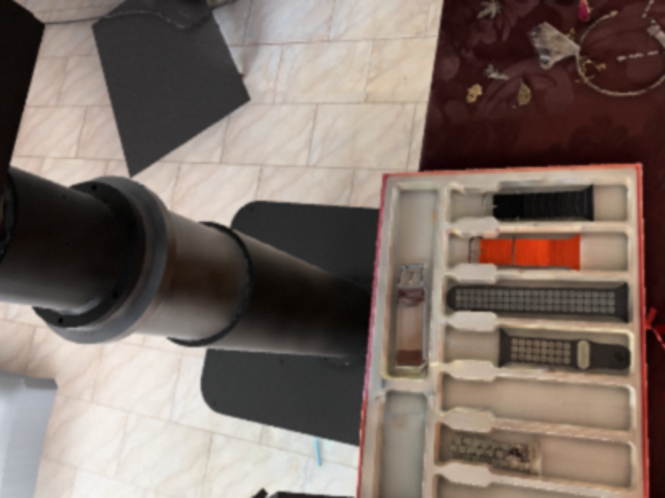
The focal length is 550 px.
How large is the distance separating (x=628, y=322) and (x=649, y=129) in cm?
17.4

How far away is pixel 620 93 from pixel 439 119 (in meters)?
0.17

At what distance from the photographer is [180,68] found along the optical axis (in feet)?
6.95

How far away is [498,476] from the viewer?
1.477ft

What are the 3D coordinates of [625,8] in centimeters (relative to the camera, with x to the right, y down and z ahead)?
(27.5, -22.5, 51.2)

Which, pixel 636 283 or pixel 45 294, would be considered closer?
pixel 636 283

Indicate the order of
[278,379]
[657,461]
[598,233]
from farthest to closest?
[278,379] > [598,233] > [657,461]

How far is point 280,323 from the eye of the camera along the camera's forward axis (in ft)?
2.61

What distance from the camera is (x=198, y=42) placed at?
2111mm

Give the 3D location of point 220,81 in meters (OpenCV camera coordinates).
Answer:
(-0.409, -0.615, 2.034)

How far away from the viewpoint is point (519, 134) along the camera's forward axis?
52.4cm

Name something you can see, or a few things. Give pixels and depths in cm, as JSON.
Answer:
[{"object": "short dark watch band", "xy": [535, 352], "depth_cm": 47.3}, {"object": "red-edged compartment box", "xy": [579, 423], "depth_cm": 45.2}, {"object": "brown leather watch band", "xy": [405, 312], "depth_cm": 52.0}, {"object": "long dark watch band", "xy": [551, 306], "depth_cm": 47.6}, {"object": "pink jewelry", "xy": [582, 8], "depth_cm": 51.4}]

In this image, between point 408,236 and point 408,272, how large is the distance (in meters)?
0.04

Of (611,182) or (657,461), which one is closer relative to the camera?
(657,461)

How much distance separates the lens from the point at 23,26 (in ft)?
1.27

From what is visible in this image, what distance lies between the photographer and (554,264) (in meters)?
0.48

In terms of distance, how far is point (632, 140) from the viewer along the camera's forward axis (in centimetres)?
48.6

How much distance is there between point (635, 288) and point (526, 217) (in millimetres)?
109
